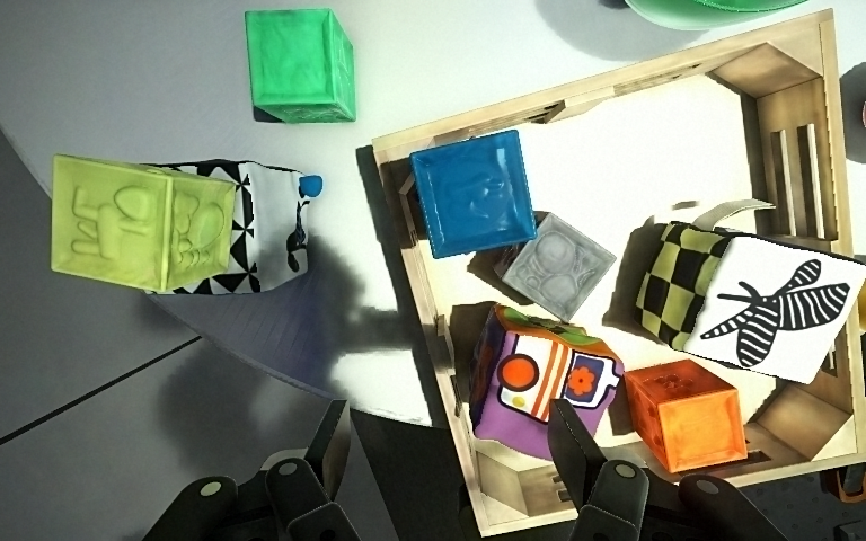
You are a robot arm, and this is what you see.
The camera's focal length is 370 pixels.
Prompt: Not the length, the width: how wide is the blue block at (476,186)?
Response: ~2.1 inches

Prompt: How far away from the viewer does the blue block at (476,186) sit?
Response: ~7.3 inches

Prompt: Depth-wise, the light green block at (169,213) or the green block at (293,79): which comes first?
Response: the light green block

